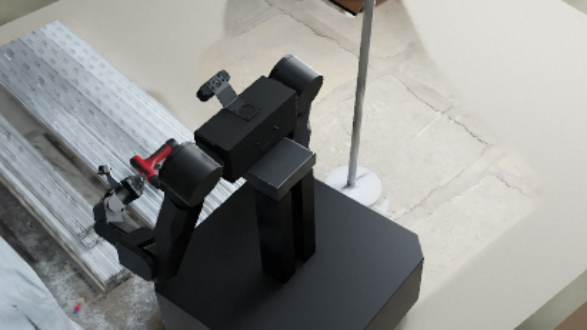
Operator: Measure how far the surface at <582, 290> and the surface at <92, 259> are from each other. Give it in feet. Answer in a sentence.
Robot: The distance of the surface at <582, 290> from the surface at <92, 259> is about 5.1 ft.
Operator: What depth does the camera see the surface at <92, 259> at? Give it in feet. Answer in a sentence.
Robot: The picture puts the surface at <92, 259> at a depth of 8.7 ft.
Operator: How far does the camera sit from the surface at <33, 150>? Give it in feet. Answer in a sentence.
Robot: Along the camera's viewing axis, the surface at <33, 150> is 9.6 ft out.
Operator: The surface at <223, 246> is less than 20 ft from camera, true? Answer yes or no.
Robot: Yes
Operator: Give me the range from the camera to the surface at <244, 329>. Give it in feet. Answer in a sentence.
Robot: The distance from the camera to the surface at <244, 329> is 7.3 ft.
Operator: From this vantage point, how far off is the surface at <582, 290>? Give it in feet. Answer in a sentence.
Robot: The distance between the lens and the surface at <582, 290> is 8.4 ft.
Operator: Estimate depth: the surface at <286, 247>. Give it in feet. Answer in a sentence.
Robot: From the viewpoint of this photo, the surface at <286, 247> is 7.3 ft away.
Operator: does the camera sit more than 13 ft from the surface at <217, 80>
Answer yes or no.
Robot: No
